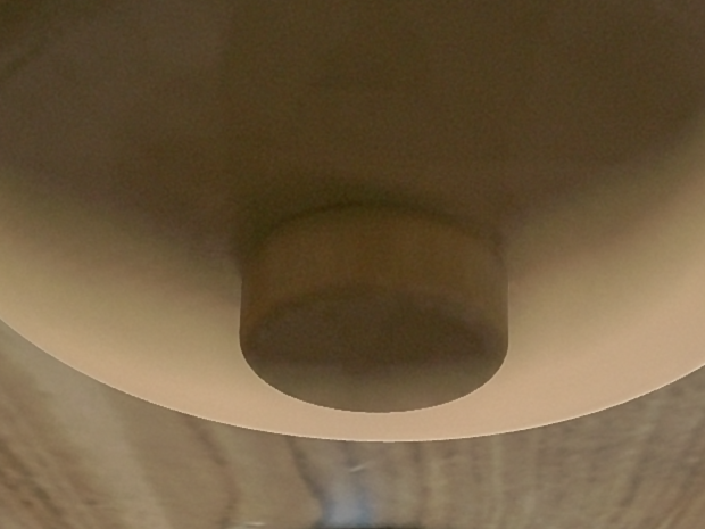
- depth reading for the point at 628,320: 10.6 cm.
- distance from the point at 143,365 to the point at 566,478: 10.1 cm.
- range to the point at 544,156: 8.3 cm.
- the point at 143,365 camera depth: 11.8 cm.
